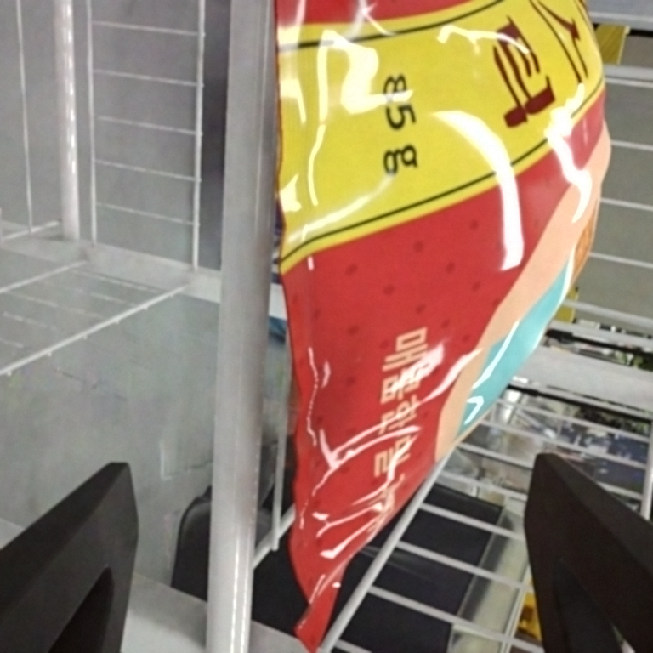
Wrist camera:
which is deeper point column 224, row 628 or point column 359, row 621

point column 359, row 621

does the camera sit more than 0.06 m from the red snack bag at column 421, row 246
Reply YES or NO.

YES.

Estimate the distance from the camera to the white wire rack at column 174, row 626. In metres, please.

0.20

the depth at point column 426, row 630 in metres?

1.63

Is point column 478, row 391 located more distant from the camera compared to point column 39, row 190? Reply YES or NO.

NO.

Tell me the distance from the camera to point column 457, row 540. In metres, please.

1.91

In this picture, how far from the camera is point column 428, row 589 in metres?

1.71

